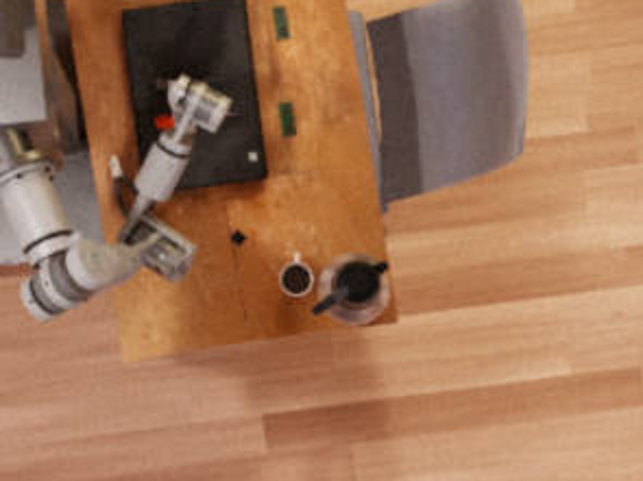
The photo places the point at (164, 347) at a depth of 4.44 metres.
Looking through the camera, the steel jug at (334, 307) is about 4.31 metres away.
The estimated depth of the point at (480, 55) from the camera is 4.44 metres.
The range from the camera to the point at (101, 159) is 4.47 metres.
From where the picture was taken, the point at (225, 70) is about 4.47 metres away.
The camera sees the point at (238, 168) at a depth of 4.45 metres.
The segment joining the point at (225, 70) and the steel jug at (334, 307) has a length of 0.55 metres.
